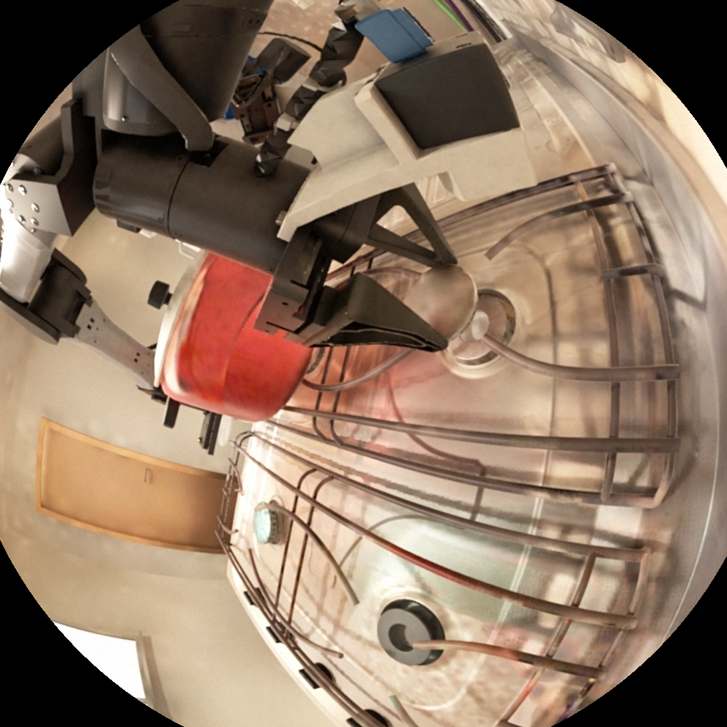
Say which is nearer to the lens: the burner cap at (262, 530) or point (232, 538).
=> The burner cap at (262, 530).
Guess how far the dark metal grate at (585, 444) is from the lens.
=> Approx. 8.4 centimetres.
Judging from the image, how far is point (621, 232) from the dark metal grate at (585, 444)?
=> Approx. 14.2 centimetres.
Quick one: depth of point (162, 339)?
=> Approx. 20.0 centimetres.
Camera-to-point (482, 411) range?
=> Approx. 17.1 centimetres.
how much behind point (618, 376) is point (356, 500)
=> Approx. 14.3 centimetres.
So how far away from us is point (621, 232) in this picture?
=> Approx. 11.1 centimetres.
